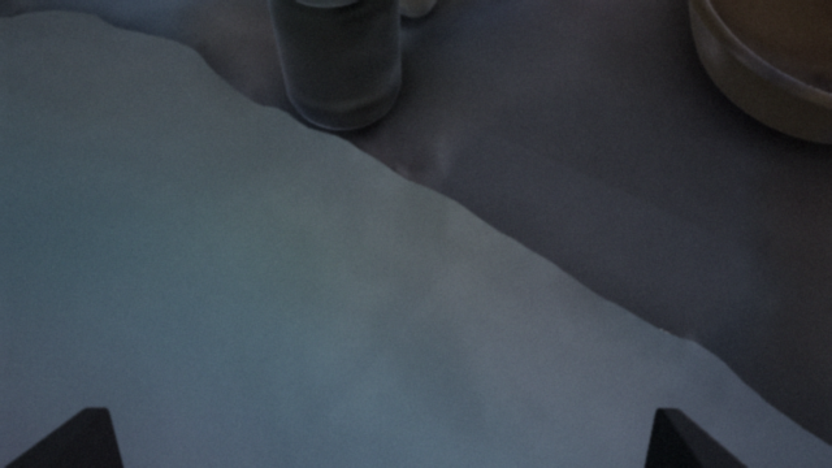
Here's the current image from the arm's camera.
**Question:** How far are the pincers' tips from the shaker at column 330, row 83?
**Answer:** 9.8 inches

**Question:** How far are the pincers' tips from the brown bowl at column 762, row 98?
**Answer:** 11.2 inches

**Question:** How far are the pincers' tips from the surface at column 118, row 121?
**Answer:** 9.1 inches

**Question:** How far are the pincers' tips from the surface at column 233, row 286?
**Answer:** 5.1 inches

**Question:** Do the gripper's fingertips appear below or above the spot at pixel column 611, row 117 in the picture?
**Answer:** below

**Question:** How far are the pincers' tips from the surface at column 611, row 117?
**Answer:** 11.5 inches

